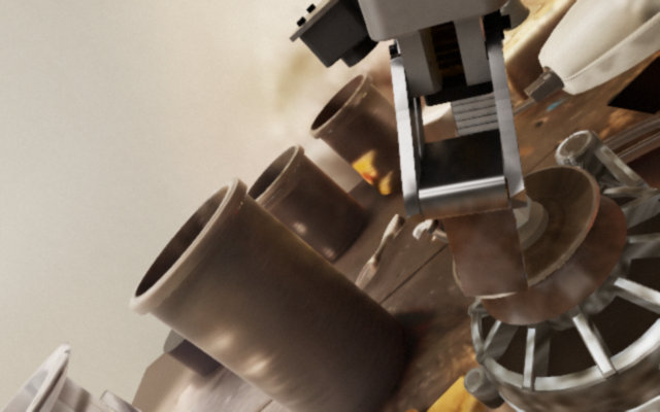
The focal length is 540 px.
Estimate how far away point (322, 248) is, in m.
0.65
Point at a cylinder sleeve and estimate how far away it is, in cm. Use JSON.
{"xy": [296, 339], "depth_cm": 37.6}
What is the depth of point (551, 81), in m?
0.44
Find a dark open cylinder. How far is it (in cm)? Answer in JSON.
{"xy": [362, 132], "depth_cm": 62.0}
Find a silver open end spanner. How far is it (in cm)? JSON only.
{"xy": [429, 225], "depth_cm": 50.4}
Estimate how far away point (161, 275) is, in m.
0.43
